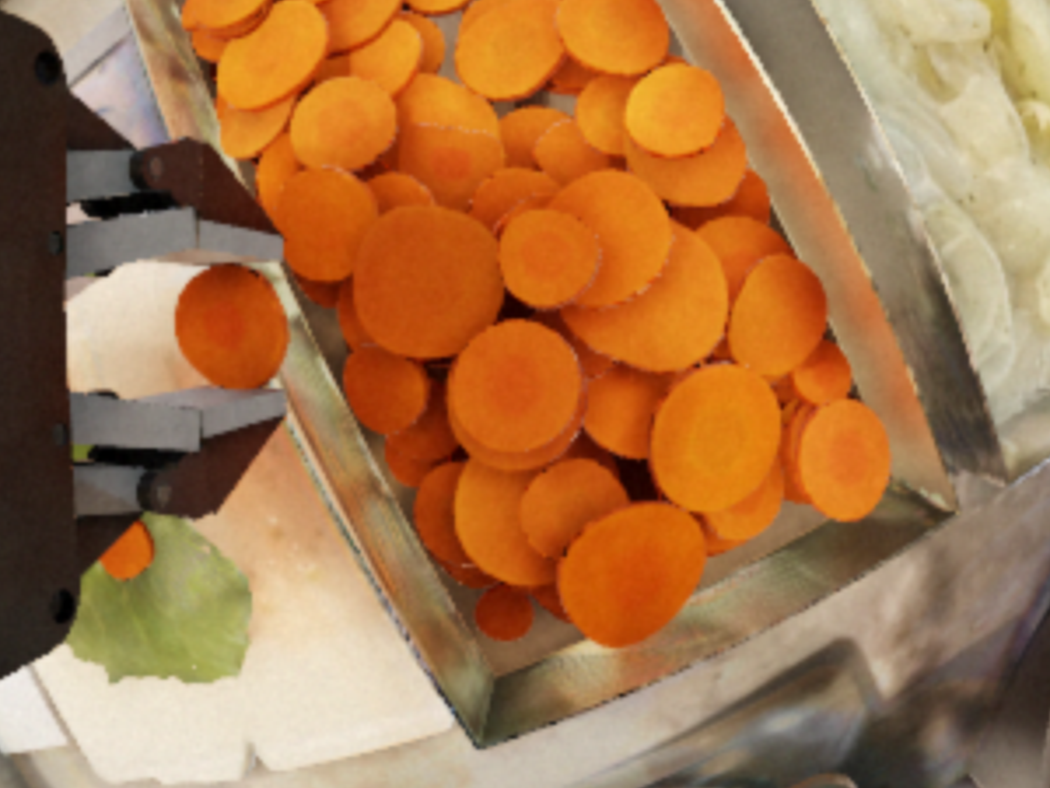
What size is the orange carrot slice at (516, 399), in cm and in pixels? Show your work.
Physical span ≈ 3.7 cm
Opposite edges: (516, 319), (516, 451)
Span in pixels = 451 − 319 = 132 px
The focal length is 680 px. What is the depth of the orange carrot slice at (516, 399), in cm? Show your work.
Distance = focal length × physical span ÷ span in pixels = 680 × 3.7 ÷ 132 = 19.1 cm
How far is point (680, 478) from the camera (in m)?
0.186
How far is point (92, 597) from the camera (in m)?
0.231
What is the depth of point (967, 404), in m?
0.174
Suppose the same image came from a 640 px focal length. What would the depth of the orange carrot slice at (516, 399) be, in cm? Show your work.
Distance = focal length × physical span ÷ span in pixels = 640 × 3.7 ÷ 132 = 17.9 cm
